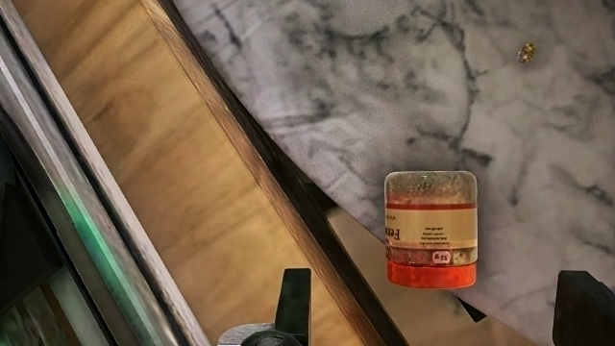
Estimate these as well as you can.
Question: Does the ray from the fingers go within 20 millimetres of the red capped spice jar at column 442, row 228? (yes/no)
Answer: No.

Question: In gripper terms, how much left/right and up/down until the tool tip points at point column 134, row 151?
Answer: Left by 129 millimetres, then up by 7 millimetres.

Question: Estimate the straight-line distance from the gripper tips to point column 130, row 114.
Answer: 216 millimetres.

Question: Next target point column 362, row 38: what gripper-frame move gets the fingertips there?
Answer: Left by 5 millimetres, then up by 65 millimetres, then forward by 192 millimetres.

Question: How far in front of the tool tip does the red capped spice jar at column 442, row 228 sit along the approach axis, ignoring sideways offset?
Answer: 111 millimetres.

Question: Approach-axis distance from fingertips to point column 134, row 151, please.
Answer: 164 millimetres.

